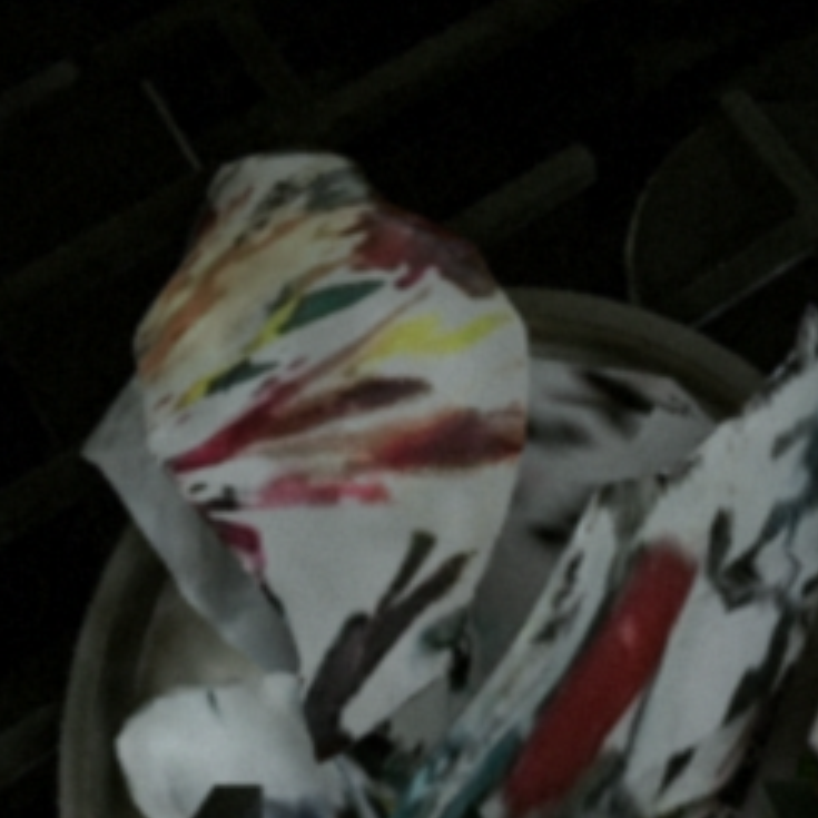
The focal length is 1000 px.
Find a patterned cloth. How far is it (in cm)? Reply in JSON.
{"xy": [669, 626], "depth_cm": 16.4}
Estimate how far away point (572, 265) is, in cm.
33.2
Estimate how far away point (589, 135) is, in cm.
34.7
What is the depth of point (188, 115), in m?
0.35
